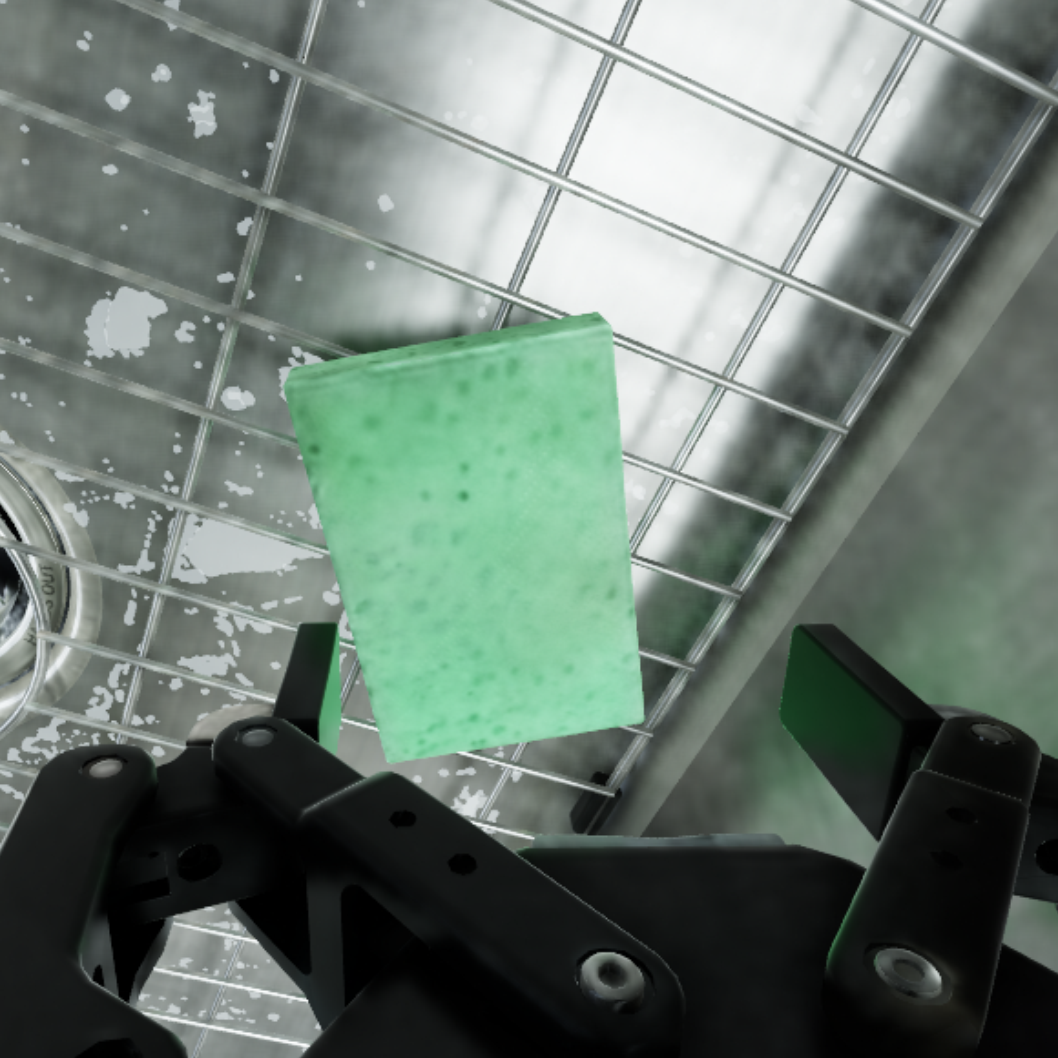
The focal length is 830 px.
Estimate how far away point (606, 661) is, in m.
0.230
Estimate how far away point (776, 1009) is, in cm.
7.4
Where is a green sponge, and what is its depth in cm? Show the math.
Location: (502, 518)
Edges: (333, 569), (627, 515)
Size in the image = √((627 - 333)² + (569 - 515)²) = 299 px
Real size ≈ 7.5 cm
Depth = focal length · real size / size in the image = 830 · 7.5 / 299 = 20.8 cm
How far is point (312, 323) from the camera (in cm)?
23.0
